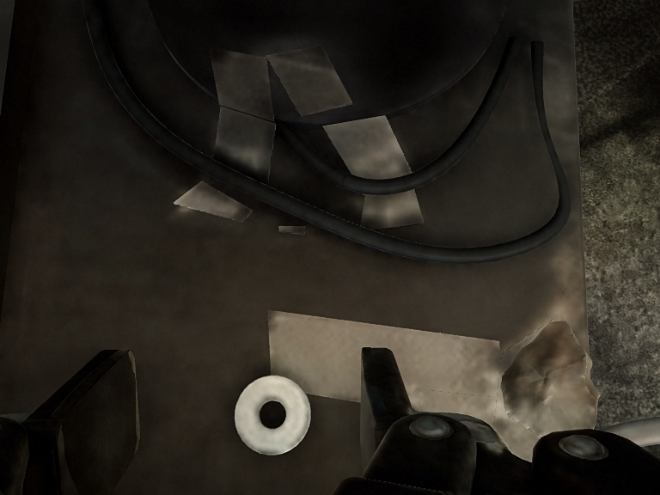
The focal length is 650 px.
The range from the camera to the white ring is 16.5 centimetres.
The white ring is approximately 1.9 centimetres in width.
